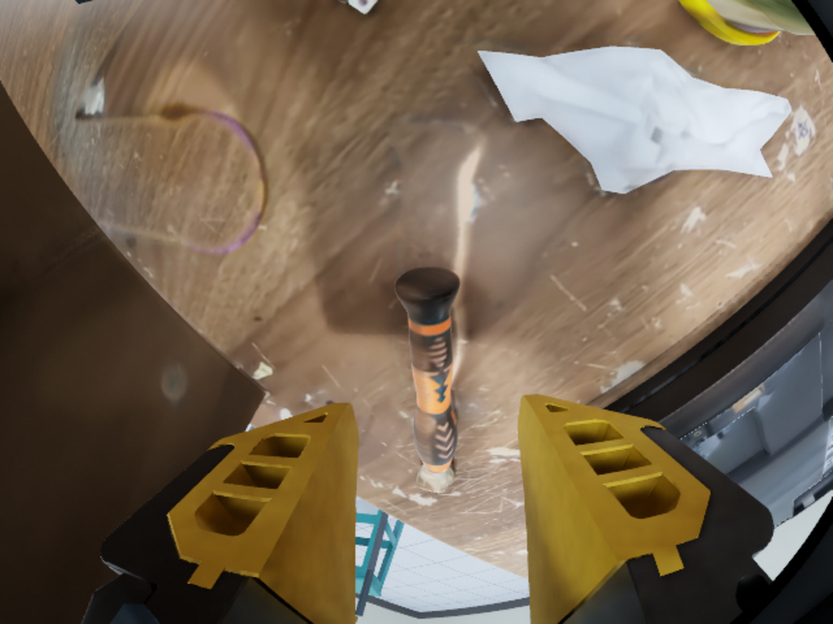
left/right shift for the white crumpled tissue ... right: 6.1 centimeters
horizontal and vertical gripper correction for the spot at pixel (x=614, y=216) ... right: 5.7 centimeters, up: 4.5 centimeters
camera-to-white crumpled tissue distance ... 8.2 centimeters
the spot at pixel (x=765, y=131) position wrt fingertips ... right: 11.2 centimeters, up: 8.6 centimeters, forward: 2.7 centimeters
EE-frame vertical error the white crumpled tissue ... up: 7.7 centimeters
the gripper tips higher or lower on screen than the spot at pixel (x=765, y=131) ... lower
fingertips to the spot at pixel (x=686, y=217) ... 10.3 centimeters
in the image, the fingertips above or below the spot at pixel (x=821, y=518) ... above
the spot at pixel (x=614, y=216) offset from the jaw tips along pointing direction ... 3.7 centimeters
